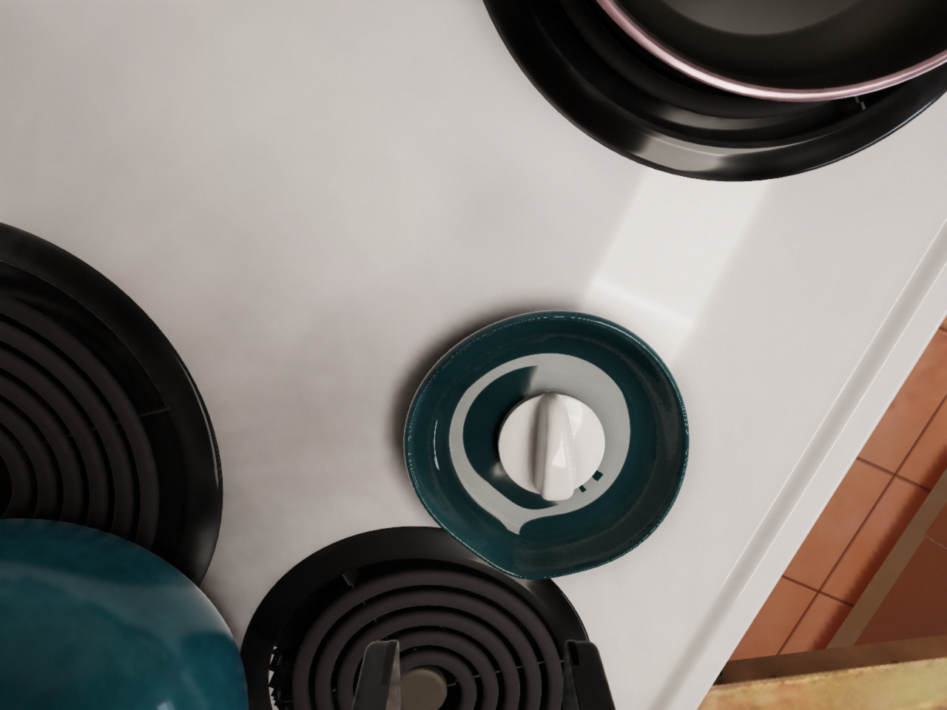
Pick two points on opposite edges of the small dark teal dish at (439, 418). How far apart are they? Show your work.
Physical span ~ 12.8 cm
Opposite edges: (413, 488), (682, 399)
Span in the image = sqrt((682 - 413)**2 + (488 - 399)**2) = 283 px
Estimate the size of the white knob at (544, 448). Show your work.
Physical span ~ 5.0 cm
Opposite edges: (513, 480), (588, 406)
Span in the image = sqrt((588 - 513)**2 + (480 - 406)**2) = 105 px
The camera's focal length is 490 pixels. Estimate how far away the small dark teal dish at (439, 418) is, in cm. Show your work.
Distance = focal length * physical span / span in the image = 490 * 12.8 / 283 = 22.2 cm
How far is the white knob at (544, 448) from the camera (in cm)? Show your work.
Distance = focal length * physical span / span in the image = 490 * 5.0 / 105 = 23.3 cm
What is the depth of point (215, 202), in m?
0.221
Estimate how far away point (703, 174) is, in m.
0.219
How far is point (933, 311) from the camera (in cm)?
22.8
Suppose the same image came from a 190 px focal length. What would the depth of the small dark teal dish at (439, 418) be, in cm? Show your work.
Distance = focal length * physical span / span in the image = 190 * 12.8 / 283 = 8.6 cm
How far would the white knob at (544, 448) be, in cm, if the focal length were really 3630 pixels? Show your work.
Distance = focal length * physical span / span in the image = 3630 * 5.0 / 105 = 172.9 cm
